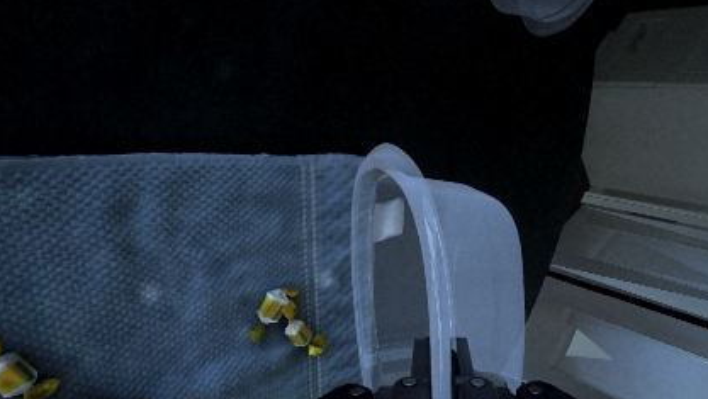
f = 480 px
Q1. Which sits further from the lens, the sweet seen at column 11, row 377 or the point at column 394, row 9? Answer in a sentence.
A1. That's the point at column 394, row 9.

Q2. what is distance of the point at column 114, row 196 to the camera
Tell me briefly.
A2. About 12.2 in from the camera.

Q3. I'd like to know which is nearer the camera: the point at column 43, row 146 or the point at column 233, row 204. Answer in a sentence.
A3. The point at column 43, row 146 is in front.

